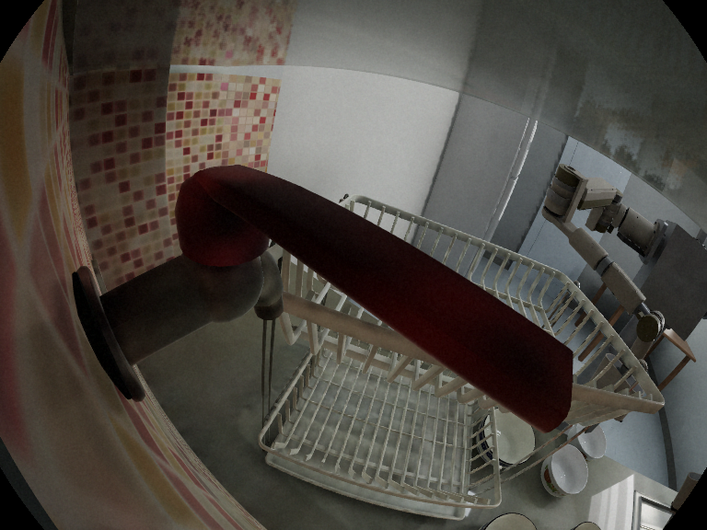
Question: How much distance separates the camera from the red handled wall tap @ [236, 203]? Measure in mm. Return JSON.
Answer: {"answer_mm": 50}

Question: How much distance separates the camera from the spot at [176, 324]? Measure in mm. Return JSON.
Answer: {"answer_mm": 64}

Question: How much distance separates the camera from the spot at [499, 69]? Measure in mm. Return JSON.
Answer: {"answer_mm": 109}

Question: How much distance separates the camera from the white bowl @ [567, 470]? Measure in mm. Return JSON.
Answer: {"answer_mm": 429}

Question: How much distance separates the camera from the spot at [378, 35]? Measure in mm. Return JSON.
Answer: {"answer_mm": 117}

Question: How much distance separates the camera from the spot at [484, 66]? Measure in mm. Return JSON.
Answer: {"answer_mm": 116}

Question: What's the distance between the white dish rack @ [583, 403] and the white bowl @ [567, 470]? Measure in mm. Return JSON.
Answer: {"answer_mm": 605}

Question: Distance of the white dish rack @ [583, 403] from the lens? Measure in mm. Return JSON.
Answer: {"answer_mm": 160}

